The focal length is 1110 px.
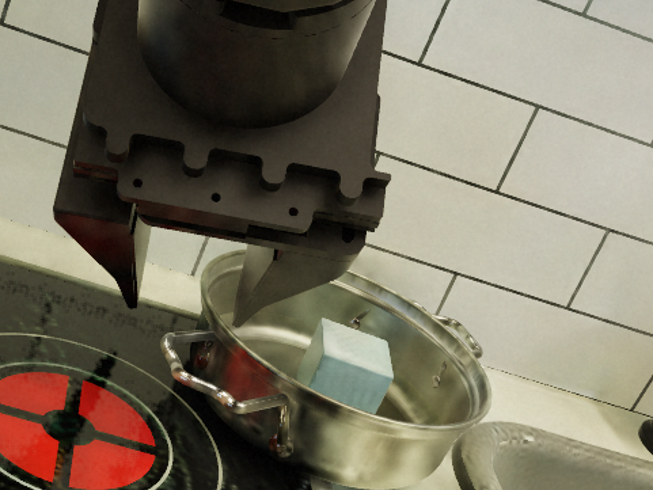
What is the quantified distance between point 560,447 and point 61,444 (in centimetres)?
19.7

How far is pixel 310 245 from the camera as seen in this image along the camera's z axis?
0.29m

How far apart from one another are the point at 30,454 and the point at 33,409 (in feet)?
0.07

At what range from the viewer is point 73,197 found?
290mm

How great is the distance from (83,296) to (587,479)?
0.20m

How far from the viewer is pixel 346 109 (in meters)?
0.29

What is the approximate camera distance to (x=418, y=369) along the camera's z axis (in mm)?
397

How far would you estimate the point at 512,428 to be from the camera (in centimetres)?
41.4

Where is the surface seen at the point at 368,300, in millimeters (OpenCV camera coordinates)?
(15, 20, 405)

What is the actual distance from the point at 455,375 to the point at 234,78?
16.5 centimetres

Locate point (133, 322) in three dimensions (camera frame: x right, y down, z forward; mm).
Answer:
(-65, 26, 374)

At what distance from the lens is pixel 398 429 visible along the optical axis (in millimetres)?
321

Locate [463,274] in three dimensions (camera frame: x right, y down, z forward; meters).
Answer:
(0.054, 0.012, 0.450)

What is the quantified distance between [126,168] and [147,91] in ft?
0.07

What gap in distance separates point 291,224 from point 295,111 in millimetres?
28

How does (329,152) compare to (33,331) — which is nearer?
(329,152)

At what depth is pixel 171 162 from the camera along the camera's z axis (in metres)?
0.28

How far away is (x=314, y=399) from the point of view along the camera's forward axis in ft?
1.04

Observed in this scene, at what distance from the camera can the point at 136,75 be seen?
0.28m
